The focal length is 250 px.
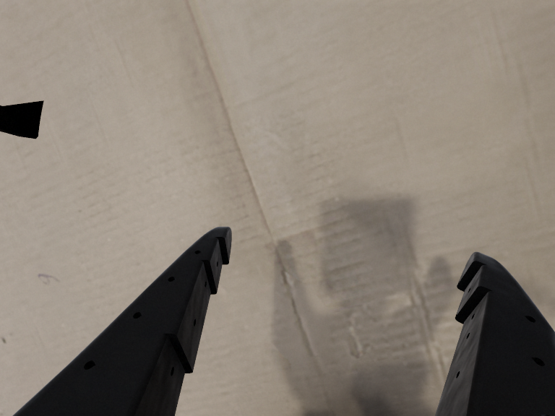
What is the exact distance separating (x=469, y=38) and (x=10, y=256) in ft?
0.933

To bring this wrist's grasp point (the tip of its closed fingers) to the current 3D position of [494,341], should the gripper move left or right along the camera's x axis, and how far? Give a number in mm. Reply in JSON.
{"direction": "right", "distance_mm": 39}

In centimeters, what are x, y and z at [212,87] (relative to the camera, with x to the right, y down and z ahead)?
(-3.3, -6.2, 12.8)

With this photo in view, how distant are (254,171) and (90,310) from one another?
0.459ft

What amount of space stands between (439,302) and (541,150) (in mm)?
82

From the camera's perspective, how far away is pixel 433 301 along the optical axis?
125 millimetres

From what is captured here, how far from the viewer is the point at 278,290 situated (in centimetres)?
13.8

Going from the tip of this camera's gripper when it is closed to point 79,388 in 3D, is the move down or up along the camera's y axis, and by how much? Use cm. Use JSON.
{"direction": "down", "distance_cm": 2.1}

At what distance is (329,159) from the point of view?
12.4 centimetres

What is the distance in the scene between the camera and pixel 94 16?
133 millimetres

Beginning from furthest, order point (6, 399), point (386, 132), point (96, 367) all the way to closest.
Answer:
1. point (6, 399)
2. point (386, 132)
3. point (96, 367)

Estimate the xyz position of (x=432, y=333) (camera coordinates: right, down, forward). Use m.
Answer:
(0.079, 0.064, 0.127)

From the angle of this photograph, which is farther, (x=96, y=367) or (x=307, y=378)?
(x=307, y=378)

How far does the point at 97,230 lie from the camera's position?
151mm

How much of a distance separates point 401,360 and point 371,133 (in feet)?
0.390

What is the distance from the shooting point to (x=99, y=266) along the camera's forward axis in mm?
154

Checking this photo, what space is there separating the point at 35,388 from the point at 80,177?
0.159m

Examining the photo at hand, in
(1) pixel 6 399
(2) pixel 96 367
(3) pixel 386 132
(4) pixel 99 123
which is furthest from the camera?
(1) pixel 6 399

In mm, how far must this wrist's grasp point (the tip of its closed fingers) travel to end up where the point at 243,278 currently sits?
67

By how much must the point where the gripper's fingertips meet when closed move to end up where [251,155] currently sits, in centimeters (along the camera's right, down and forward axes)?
(-1.4, -3.4, 4.6)

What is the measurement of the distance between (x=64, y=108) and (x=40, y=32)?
0.043m

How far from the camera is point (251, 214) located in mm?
134

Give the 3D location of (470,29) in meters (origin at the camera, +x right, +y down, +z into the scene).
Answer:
(0.083, -0.077, 0.107)

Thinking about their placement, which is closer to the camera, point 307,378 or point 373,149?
point 373,149

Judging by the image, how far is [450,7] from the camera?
0.108m

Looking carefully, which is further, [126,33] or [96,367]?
[126,33]

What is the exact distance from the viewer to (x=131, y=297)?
153 mm
